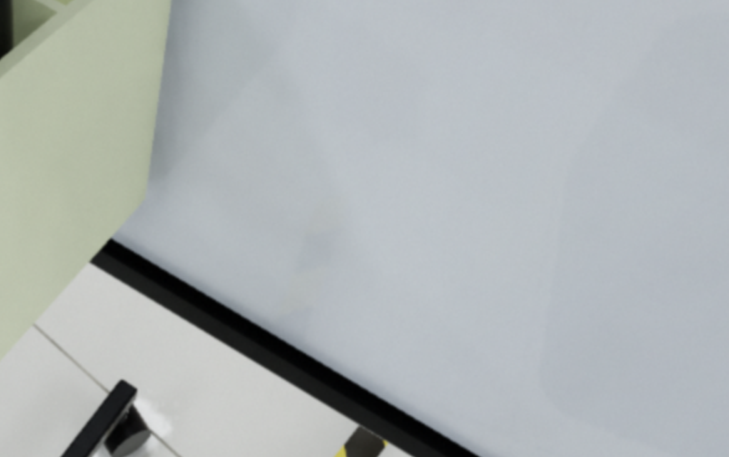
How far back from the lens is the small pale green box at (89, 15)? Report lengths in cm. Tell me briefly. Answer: 19 cm, roughly.
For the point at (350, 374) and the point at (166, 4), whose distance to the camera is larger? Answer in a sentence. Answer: The point at (350, 374) is further.
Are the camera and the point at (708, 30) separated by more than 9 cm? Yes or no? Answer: yes
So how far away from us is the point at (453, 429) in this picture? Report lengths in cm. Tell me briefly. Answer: Around 30 cm.
